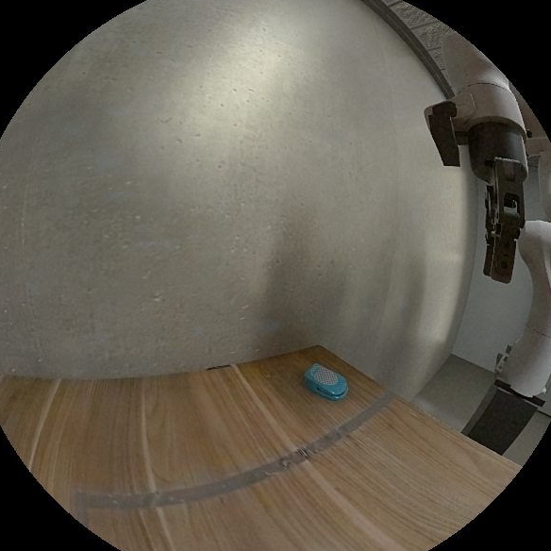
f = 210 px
Query: Give me the range from the camera to the spot at pixel (172,324). (Unit: centimetres) A rough figure will do. Answer in JSON.
Result: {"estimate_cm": 30}
Query: how far the spot at pixel (136,353) from the spot at pixel (172,324)
(Unit: centimetres) A rough figure will do. Answer in JSON.
Result: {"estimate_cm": 8}
Query: Would you say the spot at pixel (422,232) sits under 35 centimeters away from the camera? Answer in JSON.
Result: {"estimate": false}
Query: Can you estimate how far the spot at pixel (240,80) is from the spot at pixel (422,232) (centimetres)? A rough figure will do. Answer in JSON.
Result: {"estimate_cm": 78}
Query: Which is farther out, the spot at pixel (136,353) or the spot at pixel (325,110)? Answer in JSON.
Result: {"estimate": "spot at pixel (325,110)"}
Query: Which is at a greater distance from the camera, the spot at pixel (449,407) or the spot at pixel (143,108)? Answer in JSON.
Result: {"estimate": "spot at pixel (449,407)"}
Query: I'd like the distance from the camera to the spot at pixel (240,80). (Unit: centimetres) A rough figure will do. Answer in JSON.
Result: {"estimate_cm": 27}
